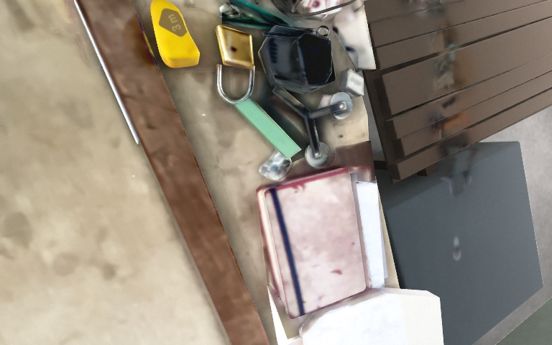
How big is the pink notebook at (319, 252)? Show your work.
Actual size ≈ 20.5 cm
Edge pixels: (304, 177), (330, 303)
Apparent size = √((330 - 304)² + (303 - 177)²) = 129 px
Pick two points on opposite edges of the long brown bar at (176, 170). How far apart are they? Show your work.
Actual size ≈ 5.3 cm
Edge pixels: (157, 179), (197, 161)
Apparent size = √((197 - 157)² + (179 - 161)²) = 44 px
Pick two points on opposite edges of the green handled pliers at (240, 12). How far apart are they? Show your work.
Actual size ≈ 8.5 cm
Edge pixels: (218, 10), (280, 18)
Apparent size = √((280 - 218)² + (18 - 10)²) = 63 px
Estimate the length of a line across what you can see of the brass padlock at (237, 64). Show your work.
Actual size ≈ 5.0 cm
Edge pixels: (216, 65), (254, 64)
Apparent size = √((254 - 216)² + (65 - 64)²) = 38 px
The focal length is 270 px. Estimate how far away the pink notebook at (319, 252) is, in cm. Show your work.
Distance = focal length · actual size / apparent size = 270 · 20.5 / 129 = 42.9 cm
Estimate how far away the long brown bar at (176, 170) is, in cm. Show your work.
Distance = focal length · actual size / apparent size = 270 · 5.3 / 44 = 32.5 cm
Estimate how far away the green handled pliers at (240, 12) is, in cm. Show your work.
Distance = focal length · actual size / apparent size = 270 · 8.5 / 63 = 36.4 cm
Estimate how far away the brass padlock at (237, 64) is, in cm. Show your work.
Distance = focal length · actual size / apparent size = 270 · 5.0 / 38 = 35.5 cm
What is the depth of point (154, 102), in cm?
33.6
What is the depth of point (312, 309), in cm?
42.6
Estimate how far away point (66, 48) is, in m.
0.315
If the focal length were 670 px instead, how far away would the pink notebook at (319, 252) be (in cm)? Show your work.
Distance = focal length · actual size / apparent size = 670 · 20.5 / 129 = 106.5 cm
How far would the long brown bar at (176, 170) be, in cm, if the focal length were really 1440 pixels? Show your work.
Distance = focal length · actual size / apparent size = 1440 · 5.3 / 44 = 173.5 cm
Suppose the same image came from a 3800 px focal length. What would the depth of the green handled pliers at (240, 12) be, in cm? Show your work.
Distance = focal length · actual size / apparent size = 3800 · 8.5 / 63 = 512.7 cm
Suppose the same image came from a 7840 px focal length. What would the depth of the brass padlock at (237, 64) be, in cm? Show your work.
Distance = focal length · actual size / apparent size = 7840 · 5.0 / 38 = 1031.6 cm
